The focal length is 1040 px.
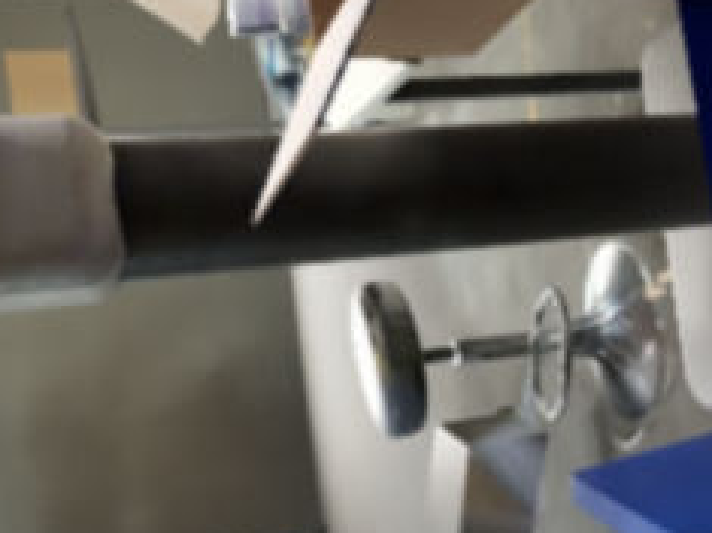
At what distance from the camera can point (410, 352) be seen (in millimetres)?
1928

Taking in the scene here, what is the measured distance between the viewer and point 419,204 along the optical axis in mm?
1030

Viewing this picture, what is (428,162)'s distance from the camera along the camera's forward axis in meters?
1.035

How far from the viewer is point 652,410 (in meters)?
2.063

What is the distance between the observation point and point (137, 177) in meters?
0.990

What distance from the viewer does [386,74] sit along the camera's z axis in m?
1.196

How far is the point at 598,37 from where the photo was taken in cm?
216.2
